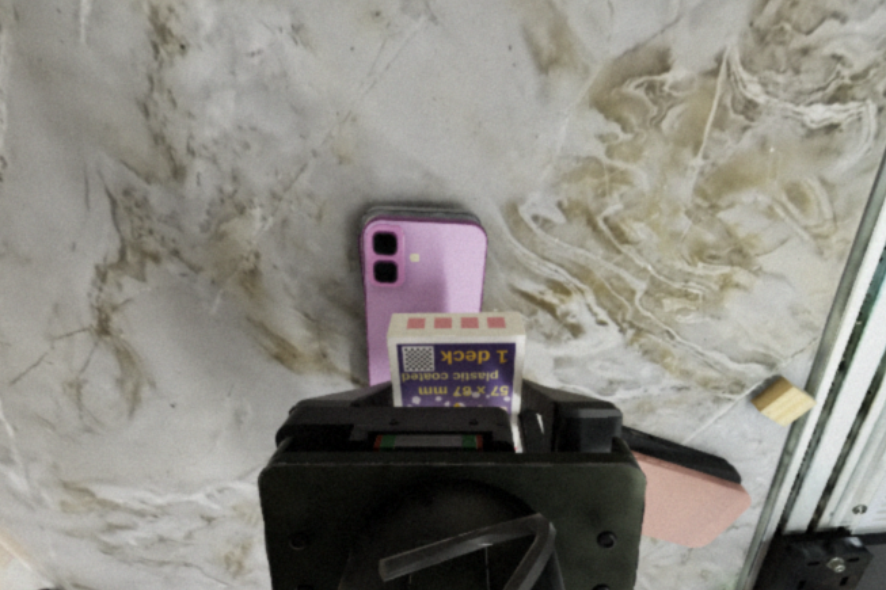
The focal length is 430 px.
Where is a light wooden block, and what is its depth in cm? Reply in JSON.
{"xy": [788, 407], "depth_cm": 32.1}
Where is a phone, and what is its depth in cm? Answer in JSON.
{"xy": [433, 212], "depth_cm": 24.4}
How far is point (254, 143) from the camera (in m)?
0.238
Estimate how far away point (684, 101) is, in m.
0.231
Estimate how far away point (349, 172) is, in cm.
24.7
